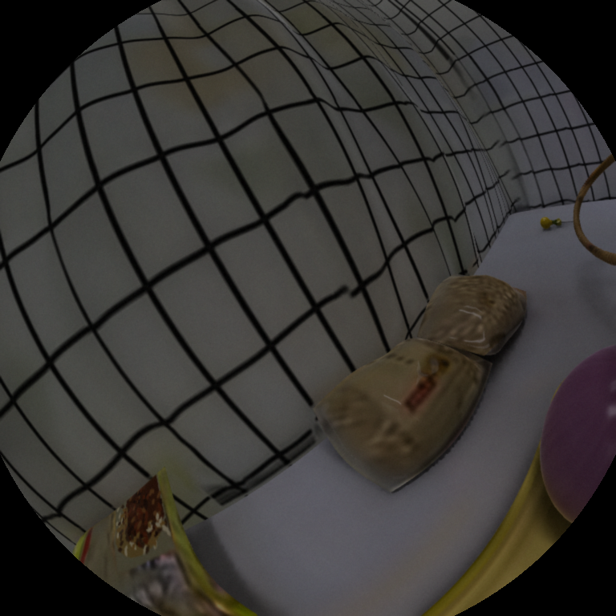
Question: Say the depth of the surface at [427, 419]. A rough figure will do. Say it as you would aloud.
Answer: eleven centimetres

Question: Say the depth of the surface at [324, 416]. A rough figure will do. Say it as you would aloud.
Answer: sixteen centimetres

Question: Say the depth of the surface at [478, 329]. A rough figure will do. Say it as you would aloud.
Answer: fourteen centimetres

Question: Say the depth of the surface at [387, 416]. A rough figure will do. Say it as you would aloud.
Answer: twelve centimetres

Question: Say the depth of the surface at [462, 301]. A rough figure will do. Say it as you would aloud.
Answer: seventeen centimetres

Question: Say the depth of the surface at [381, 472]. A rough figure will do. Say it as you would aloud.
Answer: eleven centimetres

